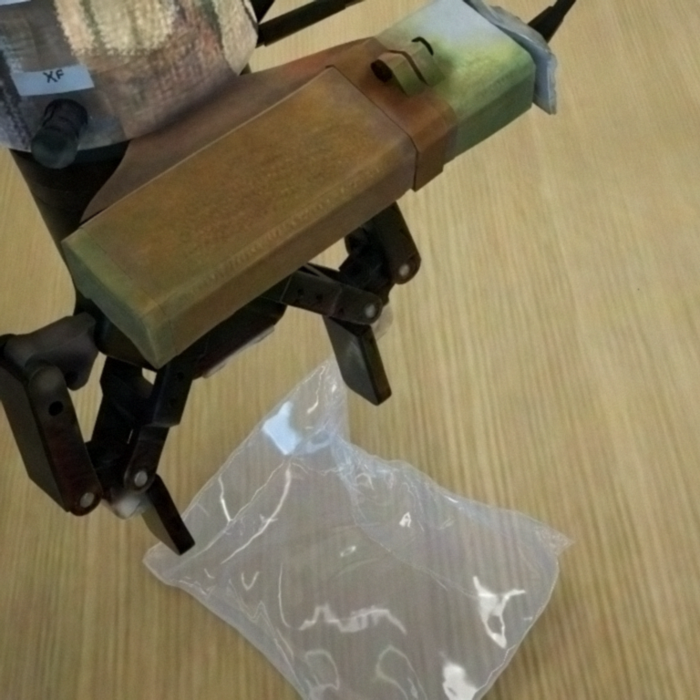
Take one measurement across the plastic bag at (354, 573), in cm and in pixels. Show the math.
Actual span ≈ 9.2 cm
Opposite edges: (279, 670), (430, 477)
Span in the image = √((430 − 279)² + (670 − 477)²) = 245 px
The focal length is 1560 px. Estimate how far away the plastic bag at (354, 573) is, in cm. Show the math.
Depth = focal length × actual span / span in the image = 1560 × 9.2 / 245 = 58.6 cm
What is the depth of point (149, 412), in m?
0.500
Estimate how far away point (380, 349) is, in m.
0.731
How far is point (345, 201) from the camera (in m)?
0.402
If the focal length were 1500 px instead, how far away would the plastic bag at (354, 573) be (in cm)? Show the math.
Depth = focal length × actual span / span in the image = 1500 × 9.2 / 245 = 56.3 cm
